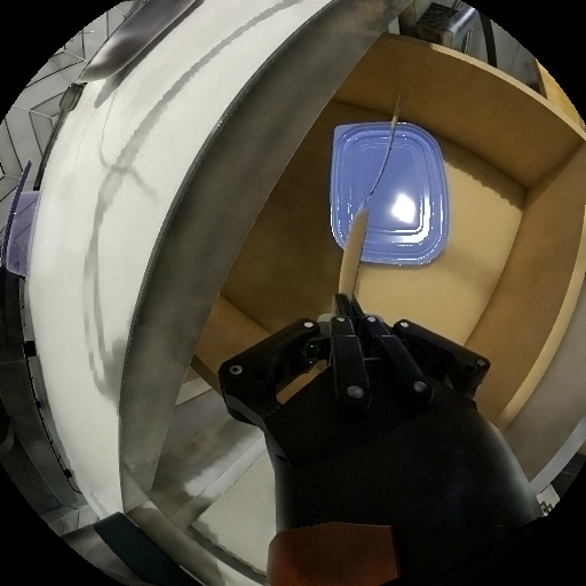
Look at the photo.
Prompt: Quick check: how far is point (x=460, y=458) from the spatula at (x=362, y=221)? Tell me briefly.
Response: About 13.4 cm apart.

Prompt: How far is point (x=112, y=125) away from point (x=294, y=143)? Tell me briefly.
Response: Roughly 8.8 cm.

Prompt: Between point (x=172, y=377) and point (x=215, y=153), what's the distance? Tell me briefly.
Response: I get 7.3 cm.

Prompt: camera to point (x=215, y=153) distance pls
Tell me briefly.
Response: That's 4.2 cm.

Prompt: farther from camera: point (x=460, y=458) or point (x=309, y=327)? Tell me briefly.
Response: Farther: point (x=309, y=327)

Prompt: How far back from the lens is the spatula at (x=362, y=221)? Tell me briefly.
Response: Roughly 13.7 cm from the viewpoint.

